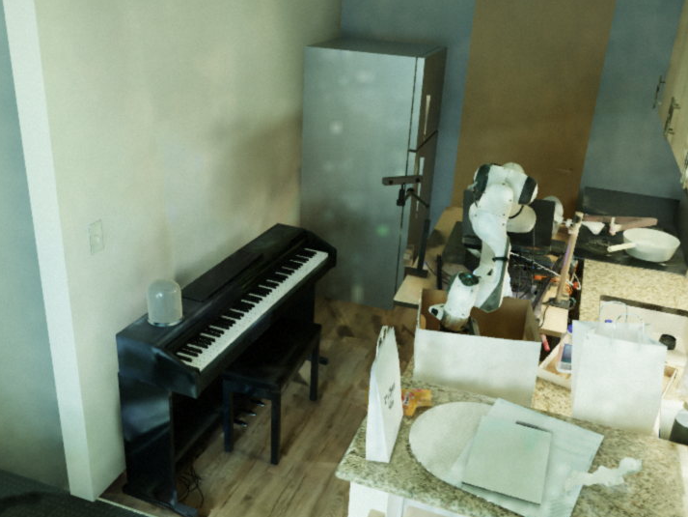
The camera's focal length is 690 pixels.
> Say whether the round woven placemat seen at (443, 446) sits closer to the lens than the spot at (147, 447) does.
Yes
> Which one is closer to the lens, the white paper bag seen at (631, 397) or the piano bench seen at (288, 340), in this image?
The white paper bag
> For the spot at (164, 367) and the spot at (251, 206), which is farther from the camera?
The spot at (251, 206)
